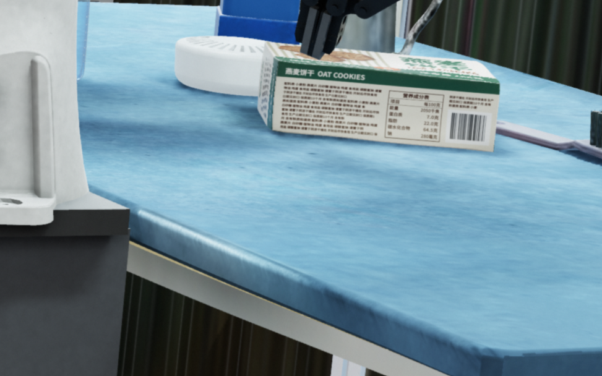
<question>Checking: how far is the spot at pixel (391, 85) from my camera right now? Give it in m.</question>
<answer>2.0</answer>
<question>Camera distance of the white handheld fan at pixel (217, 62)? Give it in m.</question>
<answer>2.2</answer>
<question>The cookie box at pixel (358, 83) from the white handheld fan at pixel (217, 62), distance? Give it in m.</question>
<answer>0.2</answer>
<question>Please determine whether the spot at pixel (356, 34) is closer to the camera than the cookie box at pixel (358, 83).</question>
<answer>Nope.</answer>
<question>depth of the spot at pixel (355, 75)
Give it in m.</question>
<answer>2.0</answer>
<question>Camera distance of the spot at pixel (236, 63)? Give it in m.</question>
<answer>2.2</answer>
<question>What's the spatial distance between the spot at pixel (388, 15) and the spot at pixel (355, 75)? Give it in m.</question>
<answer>0.4</answer>
